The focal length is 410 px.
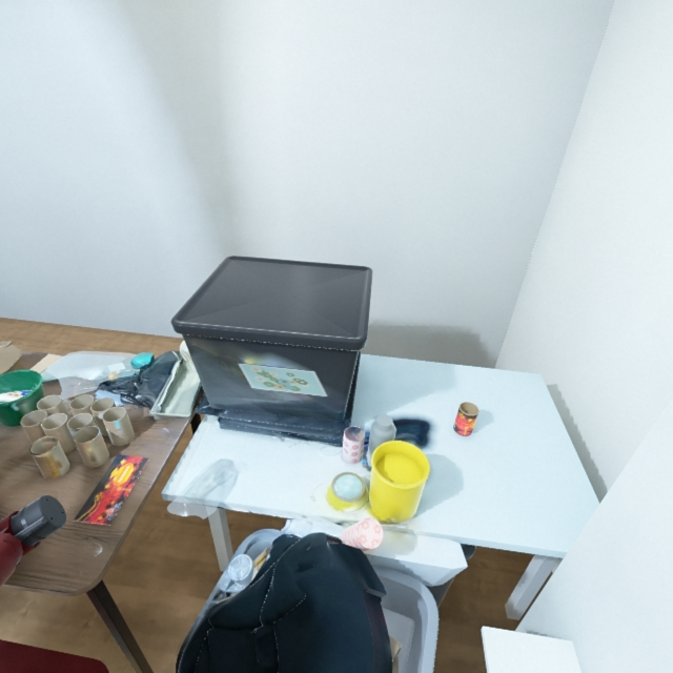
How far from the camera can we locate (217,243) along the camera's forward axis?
2476 mm

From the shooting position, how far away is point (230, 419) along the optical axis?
127.6cm

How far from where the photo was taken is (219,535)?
57.32 inches

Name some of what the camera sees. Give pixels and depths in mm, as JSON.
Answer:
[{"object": "black plastic bag", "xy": [163, 366], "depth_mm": 1377}, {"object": "stained cardboard tube", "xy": [47, 449], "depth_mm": 1079}, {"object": "black crate", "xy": [300, 351], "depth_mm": 1061}]

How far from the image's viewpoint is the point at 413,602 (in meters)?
1.015

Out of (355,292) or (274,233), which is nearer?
(355,292)

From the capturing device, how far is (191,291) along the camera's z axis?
269.2cm

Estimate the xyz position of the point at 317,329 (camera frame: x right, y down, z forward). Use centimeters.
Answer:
(-5.0, -1.8, 104.9)

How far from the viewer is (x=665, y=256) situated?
120.1cm

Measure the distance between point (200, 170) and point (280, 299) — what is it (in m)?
1.466

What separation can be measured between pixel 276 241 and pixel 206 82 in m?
0.849

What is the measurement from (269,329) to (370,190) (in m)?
1.425

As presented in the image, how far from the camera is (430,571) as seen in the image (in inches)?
40.04

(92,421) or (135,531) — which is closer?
(92,421)

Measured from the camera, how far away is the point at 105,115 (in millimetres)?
2155

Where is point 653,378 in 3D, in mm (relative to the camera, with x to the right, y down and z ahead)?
(930, 122, 1193)

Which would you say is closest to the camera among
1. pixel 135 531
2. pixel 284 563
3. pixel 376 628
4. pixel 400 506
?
pixel 376 628

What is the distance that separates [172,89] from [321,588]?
2275mm
